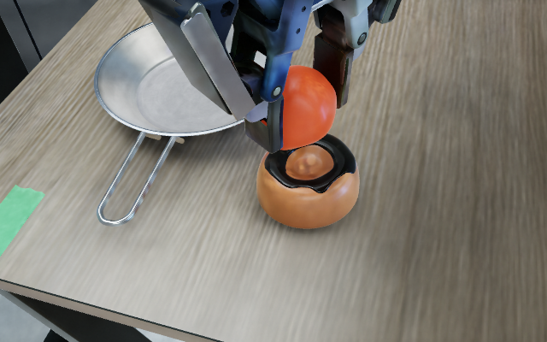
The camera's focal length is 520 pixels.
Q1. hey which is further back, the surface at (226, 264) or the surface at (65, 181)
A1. the surface at (65, 181)

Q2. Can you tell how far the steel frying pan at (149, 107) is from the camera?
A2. ~368 mm

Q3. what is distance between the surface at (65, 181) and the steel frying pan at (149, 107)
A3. ~80 mm

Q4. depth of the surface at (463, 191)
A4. ~313 mm

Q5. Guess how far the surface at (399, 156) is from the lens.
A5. ~333 mm

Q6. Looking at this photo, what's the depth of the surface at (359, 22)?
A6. ~238 mm

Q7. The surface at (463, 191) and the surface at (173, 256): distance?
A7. ~177 mm

